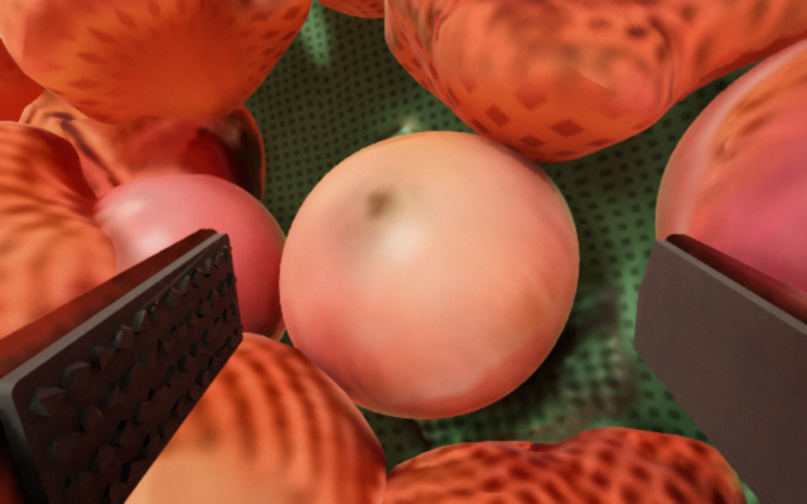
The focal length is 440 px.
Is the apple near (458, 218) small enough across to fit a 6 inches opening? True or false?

True.

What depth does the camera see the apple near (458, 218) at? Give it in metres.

0.094 metres.

